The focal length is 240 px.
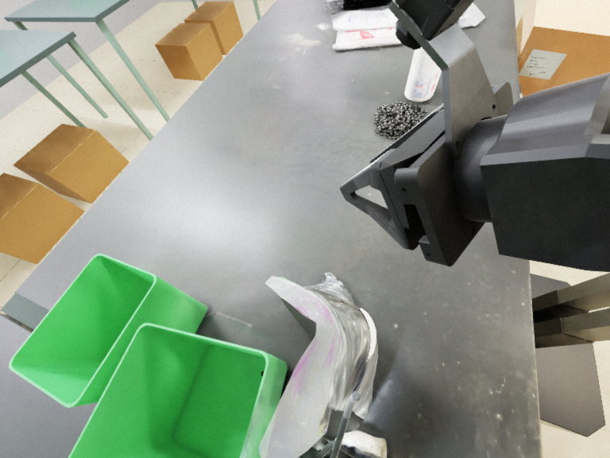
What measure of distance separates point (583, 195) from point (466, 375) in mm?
493

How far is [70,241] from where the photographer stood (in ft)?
2.359

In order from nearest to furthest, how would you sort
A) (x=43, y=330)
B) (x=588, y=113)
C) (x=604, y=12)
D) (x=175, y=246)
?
1. (x=588, y=113)
2. (x=43, y=330)
3. (x=175, y=246)
4. (x=604, y=12)

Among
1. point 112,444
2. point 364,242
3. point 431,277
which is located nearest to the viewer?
point 112,444

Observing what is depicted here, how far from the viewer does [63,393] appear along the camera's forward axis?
1.106 ft

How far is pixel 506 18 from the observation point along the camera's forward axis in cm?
100.5

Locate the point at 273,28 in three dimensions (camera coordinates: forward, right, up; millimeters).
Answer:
(1249, -162, 1035)

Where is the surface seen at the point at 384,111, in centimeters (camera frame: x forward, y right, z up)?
(79.5, 26.2, 38.5)

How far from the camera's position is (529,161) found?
0.088 meters

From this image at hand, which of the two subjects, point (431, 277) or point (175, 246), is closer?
point (431, 277)

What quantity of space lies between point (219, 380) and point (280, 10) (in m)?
1.744

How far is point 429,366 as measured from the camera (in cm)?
45.2

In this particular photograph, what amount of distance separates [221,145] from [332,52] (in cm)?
65.9

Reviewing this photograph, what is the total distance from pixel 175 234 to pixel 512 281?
2.702 ft

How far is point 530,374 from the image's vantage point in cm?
42.8

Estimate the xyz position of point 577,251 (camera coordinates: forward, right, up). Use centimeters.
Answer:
(9.5, 10.7, -0.9)

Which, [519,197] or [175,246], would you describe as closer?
[519,197]

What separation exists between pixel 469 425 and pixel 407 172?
1.675 ft

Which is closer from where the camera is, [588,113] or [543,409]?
[588,113]

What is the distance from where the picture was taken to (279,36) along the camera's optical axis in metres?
1.192

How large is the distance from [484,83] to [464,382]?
50.5 centimetres

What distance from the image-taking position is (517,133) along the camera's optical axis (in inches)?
3.91

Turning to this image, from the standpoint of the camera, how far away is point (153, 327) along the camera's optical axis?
370 mm
